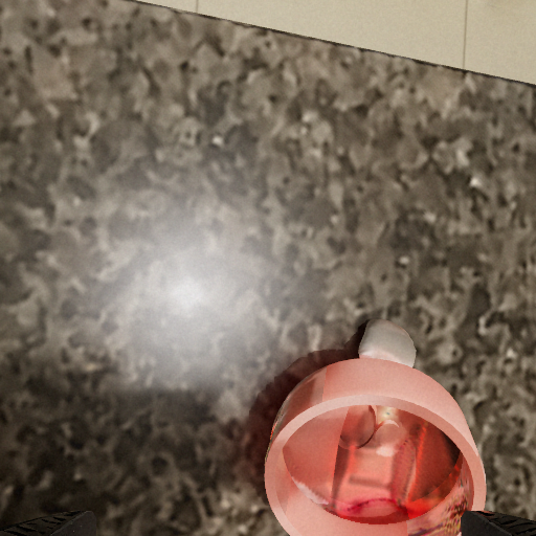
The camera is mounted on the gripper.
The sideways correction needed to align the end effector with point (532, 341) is 5.4 in right.
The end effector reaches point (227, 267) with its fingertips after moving 0.8 in left, 2.7 in up and 3.2 in forward.
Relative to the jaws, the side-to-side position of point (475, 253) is 4.1 in right.
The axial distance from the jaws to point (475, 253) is 4.4 in.
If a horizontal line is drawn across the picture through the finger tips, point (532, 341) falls above it.
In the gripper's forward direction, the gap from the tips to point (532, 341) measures 4.6 in.
